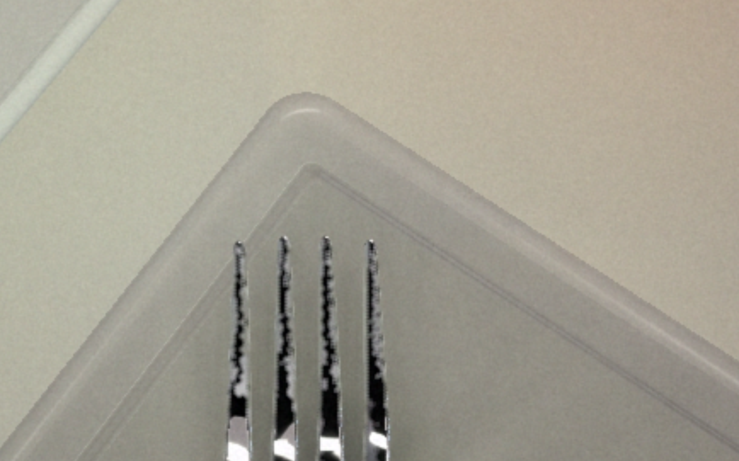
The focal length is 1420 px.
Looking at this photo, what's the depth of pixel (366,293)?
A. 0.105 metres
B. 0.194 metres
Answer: B.
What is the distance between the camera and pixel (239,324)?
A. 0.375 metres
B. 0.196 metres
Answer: B.
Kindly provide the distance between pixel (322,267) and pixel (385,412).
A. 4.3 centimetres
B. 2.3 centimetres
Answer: B.
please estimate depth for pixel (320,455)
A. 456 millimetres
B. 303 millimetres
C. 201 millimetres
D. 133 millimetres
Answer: C.
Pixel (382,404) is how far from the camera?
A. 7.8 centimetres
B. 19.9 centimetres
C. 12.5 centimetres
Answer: B.
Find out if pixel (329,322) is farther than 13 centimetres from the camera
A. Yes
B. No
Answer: A.
